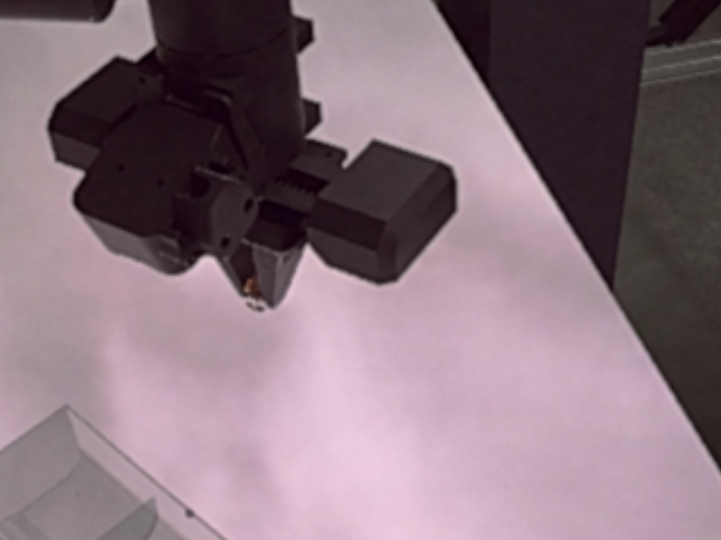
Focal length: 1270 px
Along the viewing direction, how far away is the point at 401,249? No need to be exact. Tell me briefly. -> It's about 51 cm away.
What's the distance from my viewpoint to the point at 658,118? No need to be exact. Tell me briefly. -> Estimated at 184 cm.
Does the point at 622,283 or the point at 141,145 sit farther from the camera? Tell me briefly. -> My answer is the point at 622,283.
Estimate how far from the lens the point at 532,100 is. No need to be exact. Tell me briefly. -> 110 cm or so.
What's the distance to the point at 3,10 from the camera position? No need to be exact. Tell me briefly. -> It's 50 cm away.
